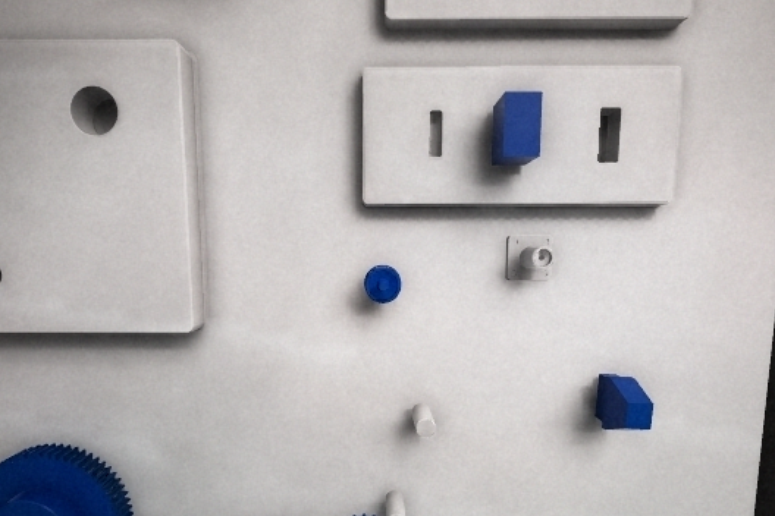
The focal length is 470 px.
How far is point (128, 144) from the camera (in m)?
0.171
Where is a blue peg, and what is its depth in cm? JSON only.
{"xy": [628, 399], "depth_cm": 17.2}
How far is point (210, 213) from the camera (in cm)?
18.8
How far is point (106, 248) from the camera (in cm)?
17.6
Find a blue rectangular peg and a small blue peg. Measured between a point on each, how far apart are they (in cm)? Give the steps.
Blue rectangular peg: at (523, 129), depth ~ 16.0 cm
Small blue peg: at (382, 279), depth ~ 17.7 cm
Gap in the image plane ~ 6.8 cm
Depth gap = 17.7 - 16.0 = 1.7 cm
Straight-line distance = sqrt(gap in the image plane**2 + depth gap**2) = sqrt(6.8**2 + 1.7**2) = 7.0 cm
